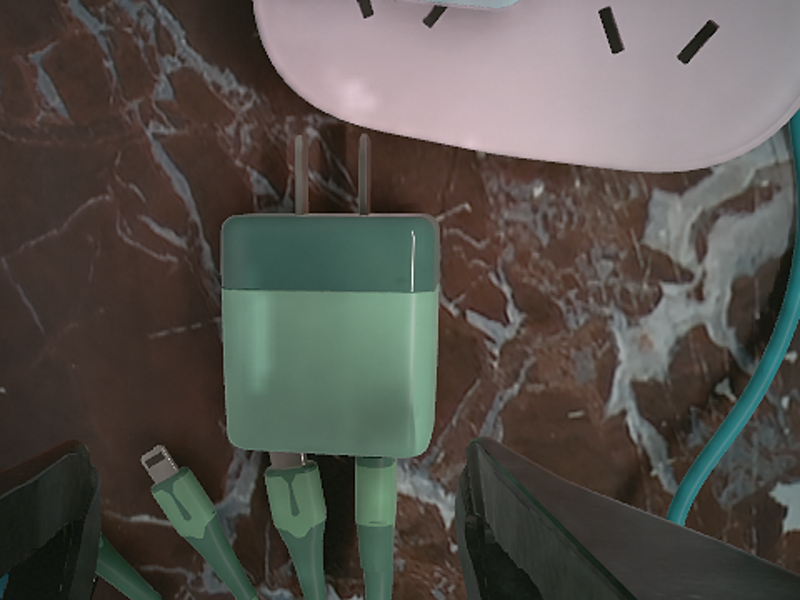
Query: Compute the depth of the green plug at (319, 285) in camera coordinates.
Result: 166 mm
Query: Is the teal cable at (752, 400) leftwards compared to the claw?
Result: no
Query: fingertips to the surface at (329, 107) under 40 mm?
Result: no
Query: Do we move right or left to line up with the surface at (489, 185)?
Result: right
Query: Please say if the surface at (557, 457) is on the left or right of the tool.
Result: right
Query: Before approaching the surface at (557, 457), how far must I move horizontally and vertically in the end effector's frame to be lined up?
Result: right: 58 mm, down: 24 mm
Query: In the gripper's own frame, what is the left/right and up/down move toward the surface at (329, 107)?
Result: right: 8 mm, up: 51 mm
